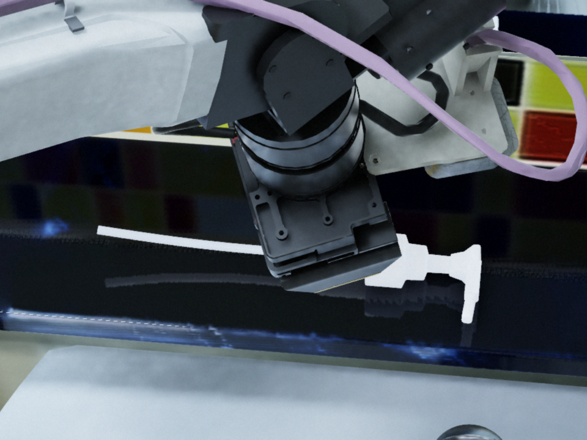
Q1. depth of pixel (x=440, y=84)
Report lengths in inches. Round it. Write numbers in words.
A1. forty inches

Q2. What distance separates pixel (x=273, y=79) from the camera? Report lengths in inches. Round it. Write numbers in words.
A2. thirty-five inches

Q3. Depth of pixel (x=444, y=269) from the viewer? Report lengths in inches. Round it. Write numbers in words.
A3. forty-seven inches

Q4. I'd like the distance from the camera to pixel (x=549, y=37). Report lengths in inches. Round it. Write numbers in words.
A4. forty-six inches

